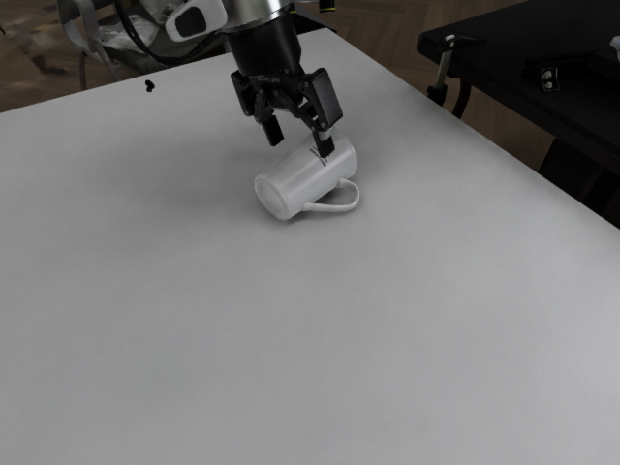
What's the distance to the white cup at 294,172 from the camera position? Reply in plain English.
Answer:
It's 56.7 cm away.
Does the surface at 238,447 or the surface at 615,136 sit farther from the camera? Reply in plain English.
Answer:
The surface at 615,136 is more distant.
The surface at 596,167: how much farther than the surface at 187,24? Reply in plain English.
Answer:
Around 25.6 cm deeper.
